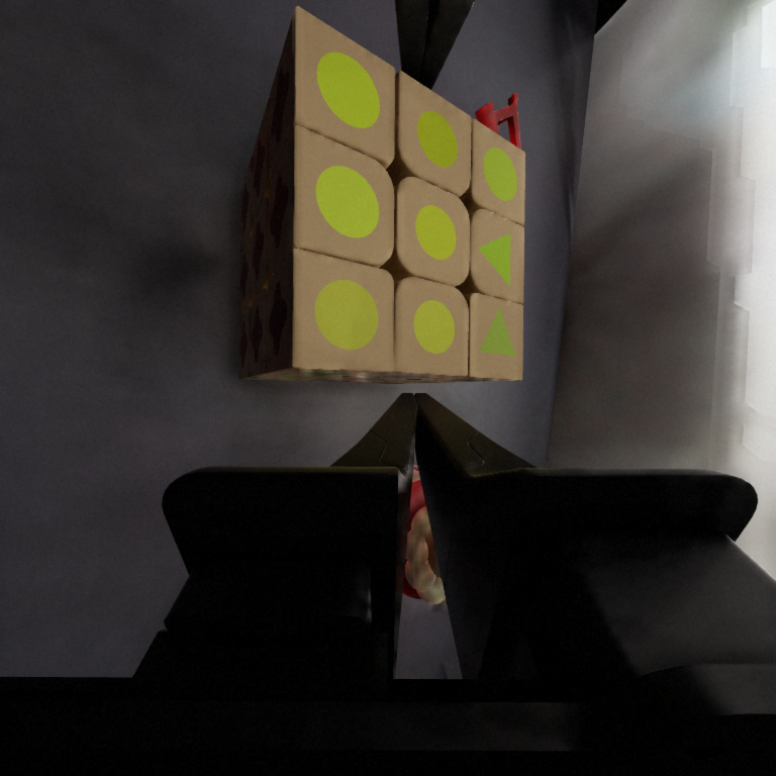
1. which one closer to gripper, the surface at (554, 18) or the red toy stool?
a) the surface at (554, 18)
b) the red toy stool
b) the red toy stool
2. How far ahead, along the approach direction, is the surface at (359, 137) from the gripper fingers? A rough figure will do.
1 centimetre
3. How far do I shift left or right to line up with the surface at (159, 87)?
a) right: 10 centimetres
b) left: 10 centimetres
b) left: 10 centimetres
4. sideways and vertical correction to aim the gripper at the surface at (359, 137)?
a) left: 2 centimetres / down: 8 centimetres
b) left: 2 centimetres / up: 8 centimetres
b) left: 2 centimetres / up: 8 centimetres
